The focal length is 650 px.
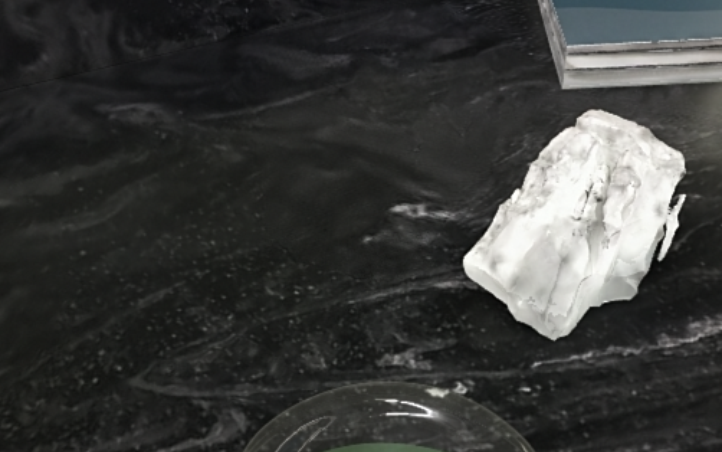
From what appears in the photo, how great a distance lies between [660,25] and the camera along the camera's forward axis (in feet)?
1.488

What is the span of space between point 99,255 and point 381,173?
0.165 metres

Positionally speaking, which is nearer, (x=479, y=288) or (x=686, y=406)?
(x=686, y=406)

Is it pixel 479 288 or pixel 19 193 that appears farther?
pixel 19 193

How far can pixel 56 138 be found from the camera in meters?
0.479

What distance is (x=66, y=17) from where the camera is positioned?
548 mm

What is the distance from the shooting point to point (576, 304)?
27.4 cm

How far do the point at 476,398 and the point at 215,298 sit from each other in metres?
0.139

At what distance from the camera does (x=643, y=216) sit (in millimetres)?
286

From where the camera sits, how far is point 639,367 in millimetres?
253

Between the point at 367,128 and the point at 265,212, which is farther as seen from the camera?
the point at 367,128

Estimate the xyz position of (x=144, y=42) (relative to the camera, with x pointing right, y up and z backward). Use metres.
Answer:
(-0.180, 0.150, -0.576)

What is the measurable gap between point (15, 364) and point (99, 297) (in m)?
0.050

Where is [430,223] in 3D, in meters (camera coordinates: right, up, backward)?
(0.037, 0.000, -0.348)

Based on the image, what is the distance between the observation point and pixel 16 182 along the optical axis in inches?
17.11

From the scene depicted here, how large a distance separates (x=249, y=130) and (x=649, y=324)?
0.292 metres

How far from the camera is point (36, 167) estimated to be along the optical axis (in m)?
0.448

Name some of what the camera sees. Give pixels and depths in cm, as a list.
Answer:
- book (588, 62): 44.5 cm
